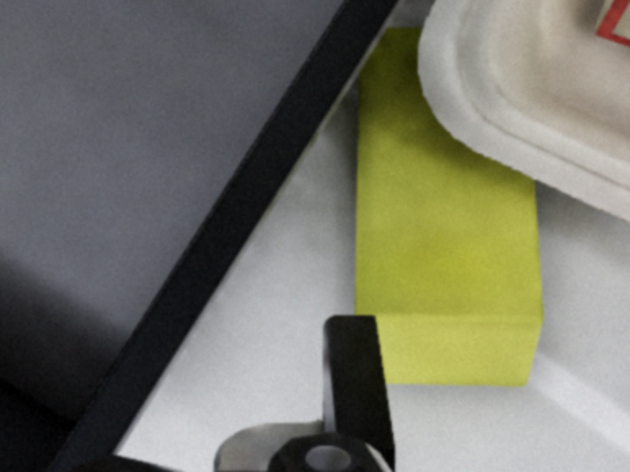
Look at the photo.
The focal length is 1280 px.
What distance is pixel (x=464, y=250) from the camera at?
about 0.207m

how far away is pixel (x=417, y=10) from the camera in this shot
about 0.234m

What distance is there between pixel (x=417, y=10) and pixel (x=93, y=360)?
about 0.086m

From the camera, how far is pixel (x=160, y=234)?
about 0.229m

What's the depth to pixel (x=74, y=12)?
about 0.235m

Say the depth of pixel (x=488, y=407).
about 0.224m

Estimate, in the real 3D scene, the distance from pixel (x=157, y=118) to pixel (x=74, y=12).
about 0.026m

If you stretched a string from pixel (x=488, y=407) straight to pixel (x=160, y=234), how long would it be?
about 0.066m

